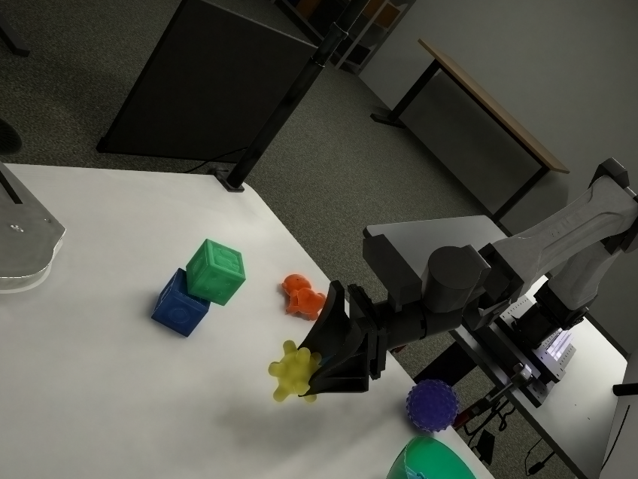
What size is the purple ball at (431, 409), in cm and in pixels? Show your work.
Actual size ~ 8.1 cm
Endpoints: (430, 432), (434, 380)
Size in pixels = sqrt((434 - 430)**2 + (432 - 380)**2) = 52 px
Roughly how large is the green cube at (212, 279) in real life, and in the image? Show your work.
Actual size ~ 7.4 cm
Endpoints: (204, 299), (226, 247)
Size in pixels = sqrt((226 - 204)**2 + (299 - 247)**2) = 56 px
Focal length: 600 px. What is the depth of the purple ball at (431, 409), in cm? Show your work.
Depth = focal length * actual size / size in pixels = 600 * 8.1 / 52 = 93.5 cm
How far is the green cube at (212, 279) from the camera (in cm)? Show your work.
Depth = focal length * actual size / size in pixels = 600 * 7.4 / 56 = 79.3 cm
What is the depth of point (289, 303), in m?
1.00
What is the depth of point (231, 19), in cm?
206.4
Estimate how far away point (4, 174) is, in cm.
74.9
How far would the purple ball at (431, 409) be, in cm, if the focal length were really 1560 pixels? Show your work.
Depth = focal length * actual size / size in pixels = 1560 * 8.1 / 52 = 243.0 cm
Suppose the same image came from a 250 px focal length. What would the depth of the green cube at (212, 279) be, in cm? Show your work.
Depth = focal length * actual size / size in pixels = 250 * 7.4 / 56 = 33.0 cm
